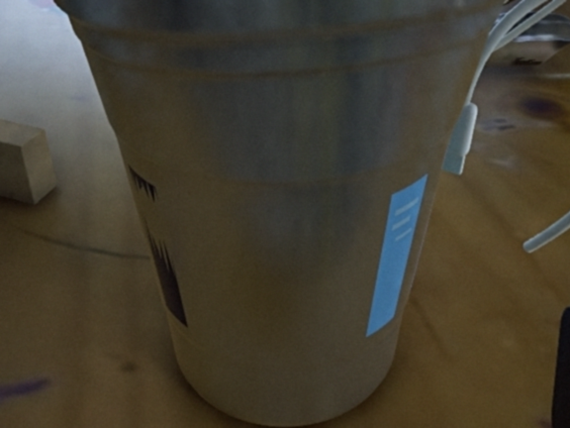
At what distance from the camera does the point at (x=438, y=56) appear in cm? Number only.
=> 13.6
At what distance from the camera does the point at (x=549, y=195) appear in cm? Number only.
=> 28.3
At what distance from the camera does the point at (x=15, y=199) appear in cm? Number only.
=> 28.2
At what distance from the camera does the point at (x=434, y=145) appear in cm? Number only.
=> 15.4
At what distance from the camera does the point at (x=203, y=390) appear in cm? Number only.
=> 19.9
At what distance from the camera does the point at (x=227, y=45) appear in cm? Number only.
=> 12.2
